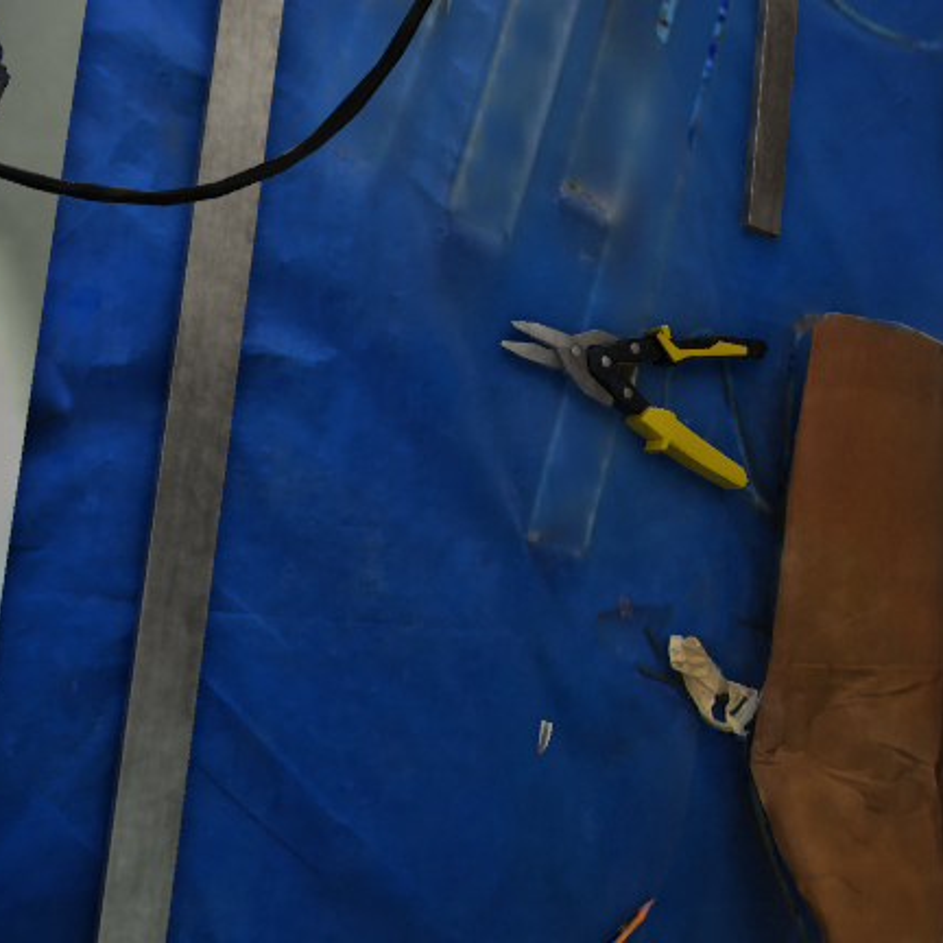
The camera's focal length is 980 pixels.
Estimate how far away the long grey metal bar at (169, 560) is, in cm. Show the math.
Real size ≈ 3.9 cm
Endpoints: (144, 557), (213, 566)
Apparent size = √((213 - 144)² + (566 - 557)²) = 70 px
Distance from the camera = focal length · real size / apparent size = 980 · 3.9 / 70 = 54.6 cm
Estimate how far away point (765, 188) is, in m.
0.848
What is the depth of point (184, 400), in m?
0.581
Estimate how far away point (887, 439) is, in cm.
85.1
